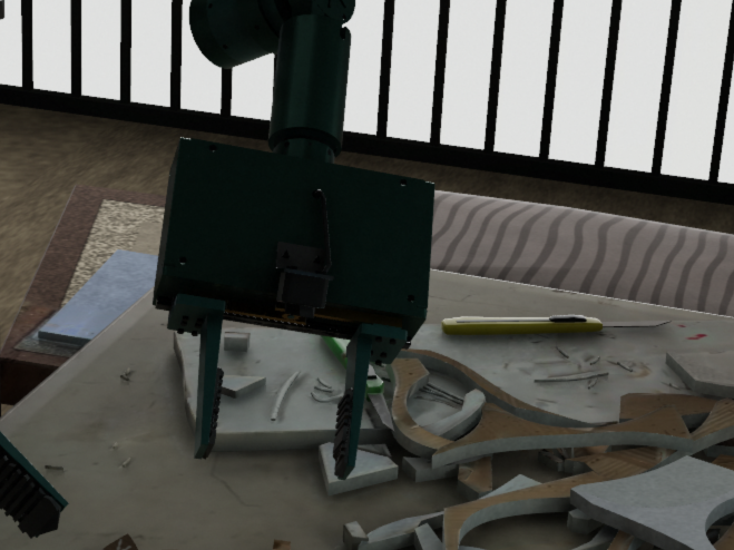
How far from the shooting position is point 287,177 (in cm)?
102.3

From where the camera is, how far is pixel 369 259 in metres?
1.014

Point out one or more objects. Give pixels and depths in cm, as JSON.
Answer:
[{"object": "foam scrap", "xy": [407, 380], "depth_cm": 123.9}]

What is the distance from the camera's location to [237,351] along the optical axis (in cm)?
129.2

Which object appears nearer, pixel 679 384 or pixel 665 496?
pixel 665 496

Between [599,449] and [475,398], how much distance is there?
90 millimetres

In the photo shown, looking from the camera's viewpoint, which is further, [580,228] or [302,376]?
[580,228]

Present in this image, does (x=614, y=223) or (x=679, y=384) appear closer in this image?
(x=679, y=384)

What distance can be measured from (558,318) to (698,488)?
0.894 ft

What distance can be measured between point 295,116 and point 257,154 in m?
0.037

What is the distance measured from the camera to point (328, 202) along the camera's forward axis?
1.023 metres

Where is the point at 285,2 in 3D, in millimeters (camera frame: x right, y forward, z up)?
(-50, 1098, 166)

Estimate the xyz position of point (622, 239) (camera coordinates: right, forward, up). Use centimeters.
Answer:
(26.0, 183.8, 3.6)

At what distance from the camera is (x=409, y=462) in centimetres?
115.9

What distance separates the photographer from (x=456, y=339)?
1334 millimetres

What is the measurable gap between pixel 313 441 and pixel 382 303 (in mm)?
208

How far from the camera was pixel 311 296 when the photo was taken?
966 millimetres

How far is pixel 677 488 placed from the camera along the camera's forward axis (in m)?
1.105
